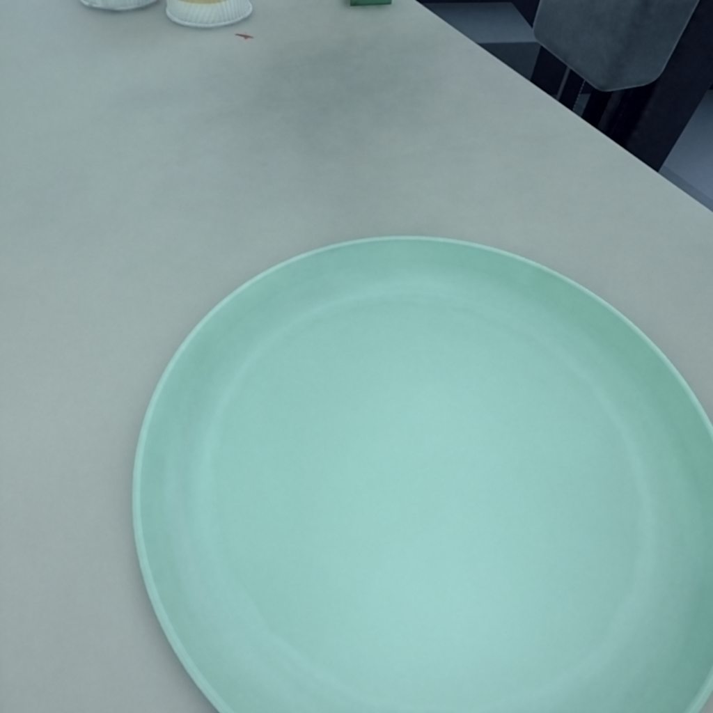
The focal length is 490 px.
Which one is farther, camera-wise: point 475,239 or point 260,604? point 475,239
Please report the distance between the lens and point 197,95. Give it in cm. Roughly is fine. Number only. 35
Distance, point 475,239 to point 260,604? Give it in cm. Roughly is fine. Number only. 21
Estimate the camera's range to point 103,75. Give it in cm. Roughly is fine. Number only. 36
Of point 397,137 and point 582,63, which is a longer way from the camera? point 582,63
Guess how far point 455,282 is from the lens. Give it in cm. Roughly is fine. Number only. 22
